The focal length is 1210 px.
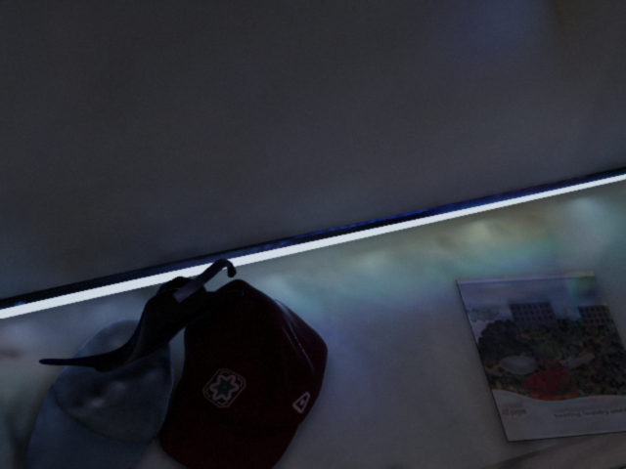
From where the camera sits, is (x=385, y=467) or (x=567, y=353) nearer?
(x=385, y=467)

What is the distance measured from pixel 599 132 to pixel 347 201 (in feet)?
1.35

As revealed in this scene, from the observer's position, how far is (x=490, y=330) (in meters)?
1.74

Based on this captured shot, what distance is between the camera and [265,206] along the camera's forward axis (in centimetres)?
167.6

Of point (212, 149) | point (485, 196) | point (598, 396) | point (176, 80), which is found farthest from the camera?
point (485, 196)

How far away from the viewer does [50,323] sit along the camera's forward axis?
1649mm

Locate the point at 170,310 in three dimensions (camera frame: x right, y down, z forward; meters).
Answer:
(-0.184, 0.098, 1.567)

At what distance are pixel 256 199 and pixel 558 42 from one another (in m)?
0.46

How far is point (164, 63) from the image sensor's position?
4.624ft

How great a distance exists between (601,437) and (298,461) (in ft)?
1.47

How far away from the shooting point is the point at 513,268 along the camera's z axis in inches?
71.97

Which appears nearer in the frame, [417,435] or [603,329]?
[417,435]

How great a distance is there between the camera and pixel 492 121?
5.644 ft

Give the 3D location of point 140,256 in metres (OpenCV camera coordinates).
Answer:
(-0.236, 0.030, 1.659)

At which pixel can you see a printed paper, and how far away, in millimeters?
(543,344), 1734 millimeters

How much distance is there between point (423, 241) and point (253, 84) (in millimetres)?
468

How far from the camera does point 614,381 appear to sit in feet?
5.60

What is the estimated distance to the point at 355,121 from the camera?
5.282 feet

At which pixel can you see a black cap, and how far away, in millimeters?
[154, 332], 1557 millimeters

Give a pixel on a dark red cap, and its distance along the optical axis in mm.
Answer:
(246, 372), 1548 mm
